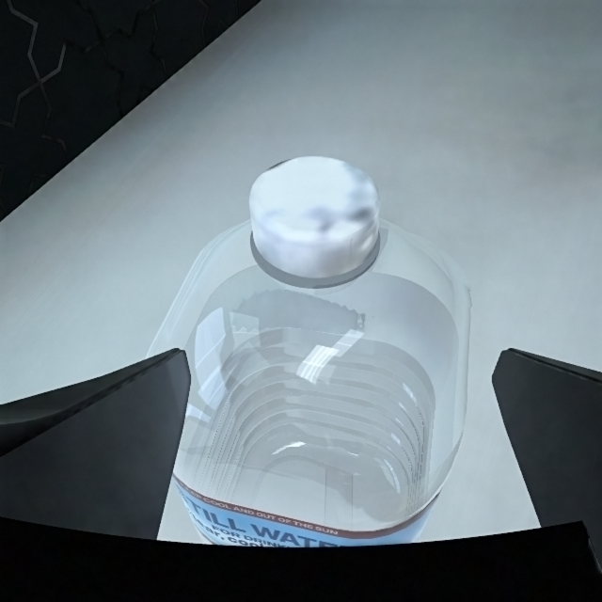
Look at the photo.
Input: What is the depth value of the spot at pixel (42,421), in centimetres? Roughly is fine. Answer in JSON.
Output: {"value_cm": 7}
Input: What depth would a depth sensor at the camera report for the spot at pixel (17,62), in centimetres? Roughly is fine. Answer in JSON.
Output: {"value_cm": 59}
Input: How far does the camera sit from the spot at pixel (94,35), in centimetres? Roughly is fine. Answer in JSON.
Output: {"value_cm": 67}
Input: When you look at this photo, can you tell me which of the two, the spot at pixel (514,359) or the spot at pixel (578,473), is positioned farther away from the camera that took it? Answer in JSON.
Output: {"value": "spot at pixel (514,359)"}
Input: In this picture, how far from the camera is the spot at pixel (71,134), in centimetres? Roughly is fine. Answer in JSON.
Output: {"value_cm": 69}
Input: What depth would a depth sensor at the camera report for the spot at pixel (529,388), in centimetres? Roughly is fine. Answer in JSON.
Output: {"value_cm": 12}
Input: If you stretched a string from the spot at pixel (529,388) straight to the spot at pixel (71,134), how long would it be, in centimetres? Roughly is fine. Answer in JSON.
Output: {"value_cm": 69}
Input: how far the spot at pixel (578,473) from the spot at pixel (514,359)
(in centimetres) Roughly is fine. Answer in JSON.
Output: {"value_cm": 3}
